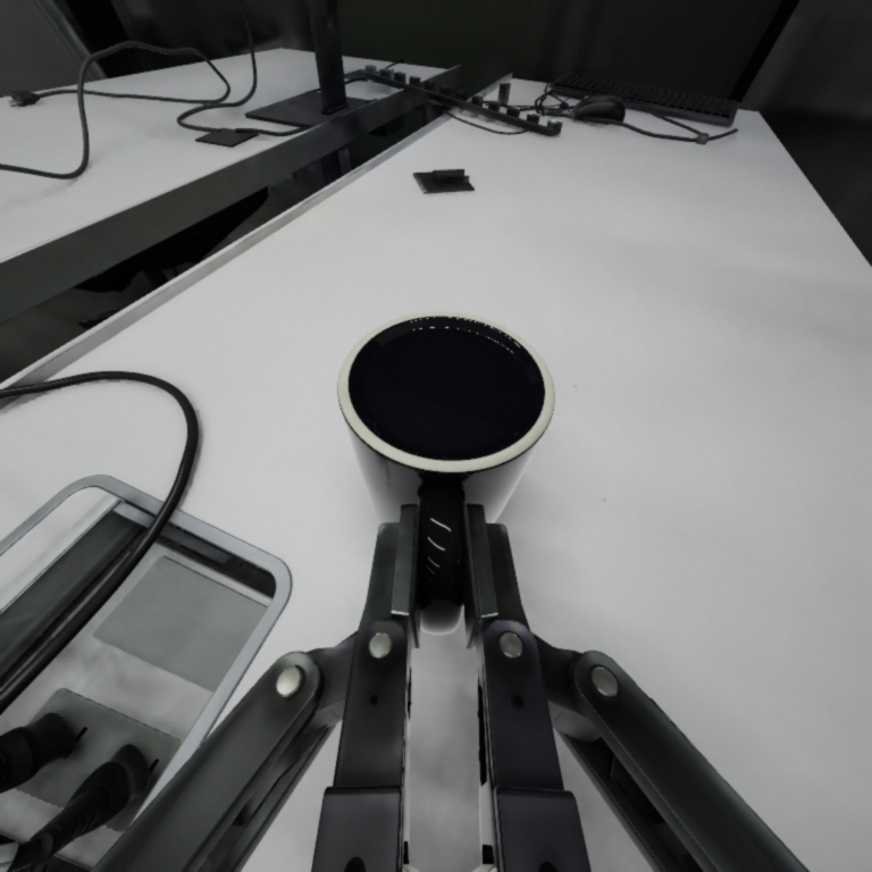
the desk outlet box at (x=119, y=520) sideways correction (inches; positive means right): -7
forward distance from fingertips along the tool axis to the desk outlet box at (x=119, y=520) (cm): 4
